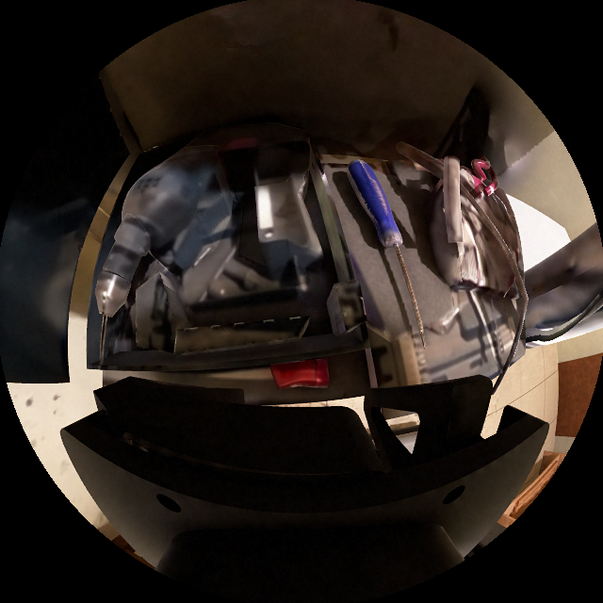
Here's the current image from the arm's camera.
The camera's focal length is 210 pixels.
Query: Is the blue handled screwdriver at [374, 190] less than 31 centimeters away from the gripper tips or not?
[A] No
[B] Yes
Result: [B]
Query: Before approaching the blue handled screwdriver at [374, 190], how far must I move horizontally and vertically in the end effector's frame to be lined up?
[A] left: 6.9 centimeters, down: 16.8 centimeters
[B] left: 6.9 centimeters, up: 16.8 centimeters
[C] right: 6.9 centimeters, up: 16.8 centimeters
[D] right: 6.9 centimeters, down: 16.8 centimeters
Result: [C]
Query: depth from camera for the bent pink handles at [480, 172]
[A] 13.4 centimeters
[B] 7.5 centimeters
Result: [A]
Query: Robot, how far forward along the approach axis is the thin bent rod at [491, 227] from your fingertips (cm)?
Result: 1.8 centimeters
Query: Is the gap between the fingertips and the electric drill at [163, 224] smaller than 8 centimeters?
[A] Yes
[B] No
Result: [B]
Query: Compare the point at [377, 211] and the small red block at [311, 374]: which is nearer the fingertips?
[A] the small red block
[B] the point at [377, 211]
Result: [A]
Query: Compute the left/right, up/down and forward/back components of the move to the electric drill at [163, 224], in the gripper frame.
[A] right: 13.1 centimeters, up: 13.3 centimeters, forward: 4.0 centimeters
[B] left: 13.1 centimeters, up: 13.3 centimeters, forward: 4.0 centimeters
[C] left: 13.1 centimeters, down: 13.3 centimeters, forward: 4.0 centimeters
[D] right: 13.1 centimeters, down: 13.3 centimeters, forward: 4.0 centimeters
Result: [B]
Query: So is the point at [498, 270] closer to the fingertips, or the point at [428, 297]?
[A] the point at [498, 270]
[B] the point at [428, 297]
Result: [B]
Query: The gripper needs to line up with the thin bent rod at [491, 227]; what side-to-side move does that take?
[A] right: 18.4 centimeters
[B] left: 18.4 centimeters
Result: [A]
